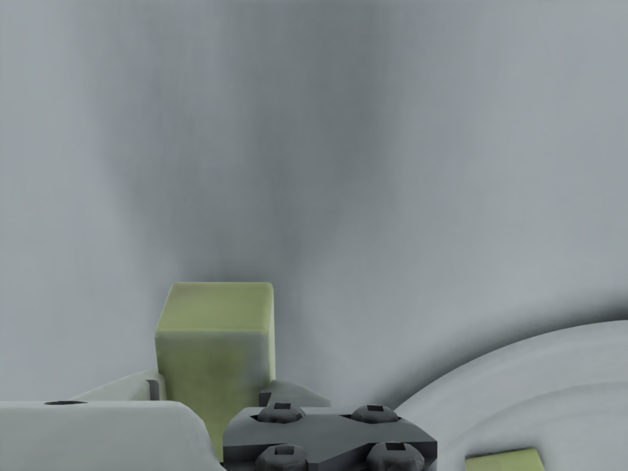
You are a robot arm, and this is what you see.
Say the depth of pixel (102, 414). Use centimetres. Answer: About 7.1 centimetres
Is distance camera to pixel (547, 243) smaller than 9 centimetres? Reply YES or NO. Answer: NO
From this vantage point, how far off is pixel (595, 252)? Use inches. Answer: About 7.2 inches
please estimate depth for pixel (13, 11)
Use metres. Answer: About 0.161 metres
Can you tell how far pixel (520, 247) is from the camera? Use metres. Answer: About 0.183 metres
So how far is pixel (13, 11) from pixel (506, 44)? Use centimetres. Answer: About 11.0 centimetres
